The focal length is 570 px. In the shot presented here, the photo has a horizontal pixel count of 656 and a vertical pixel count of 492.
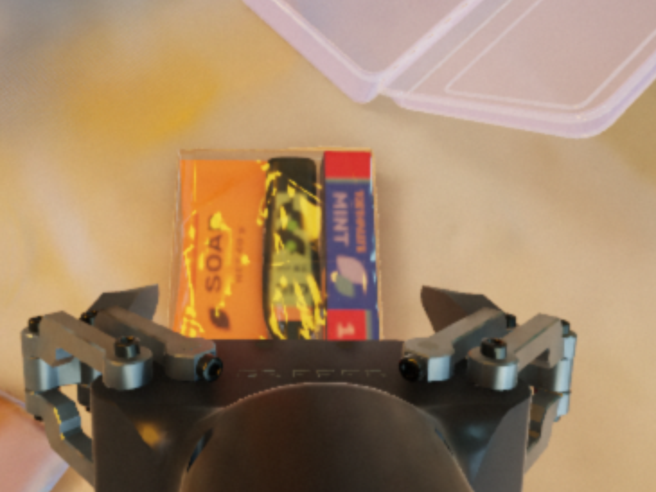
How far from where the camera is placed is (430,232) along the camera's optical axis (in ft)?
0.952

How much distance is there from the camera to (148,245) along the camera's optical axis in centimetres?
27.2

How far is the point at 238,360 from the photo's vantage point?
0.131m

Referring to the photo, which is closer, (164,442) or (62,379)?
(164,442)

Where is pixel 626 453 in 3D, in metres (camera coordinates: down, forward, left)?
(0.093, 0.275, -0.132)

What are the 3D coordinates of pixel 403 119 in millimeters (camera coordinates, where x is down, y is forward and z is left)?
(-68, 304, -39)

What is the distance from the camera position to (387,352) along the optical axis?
0.140 m

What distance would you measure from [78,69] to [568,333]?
0.266 metres

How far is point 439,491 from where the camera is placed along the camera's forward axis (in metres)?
0.073

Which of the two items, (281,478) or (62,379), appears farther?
(62,379)

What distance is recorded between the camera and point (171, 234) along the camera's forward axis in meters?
0.275

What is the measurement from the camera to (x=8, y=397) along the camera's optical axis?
239 mm

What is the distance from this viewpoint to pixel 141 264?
0.270 m

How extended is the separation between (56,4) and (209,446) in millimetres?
299

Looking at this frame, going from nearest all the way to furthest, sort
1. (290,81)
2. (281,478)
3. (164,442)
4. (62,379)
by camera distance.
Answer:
(281,478) < (164,442) < (62,379) < (290,81)

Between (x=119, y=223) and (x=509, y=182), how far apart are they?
7.84 inches

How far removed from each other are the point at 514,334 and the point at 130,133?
222mm

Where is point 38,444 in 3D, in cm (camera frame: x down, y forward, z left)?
(8.3, 23.2, 12.2)

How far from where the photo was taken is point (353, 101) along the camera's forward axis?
0.304 meters

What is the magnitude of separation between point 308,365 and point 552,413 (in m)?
0.071

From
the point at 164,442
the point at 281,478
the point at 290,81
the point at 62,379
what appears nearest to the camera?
the point at 281,478

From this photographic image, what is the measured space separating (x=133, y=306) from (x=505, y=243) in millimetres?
191
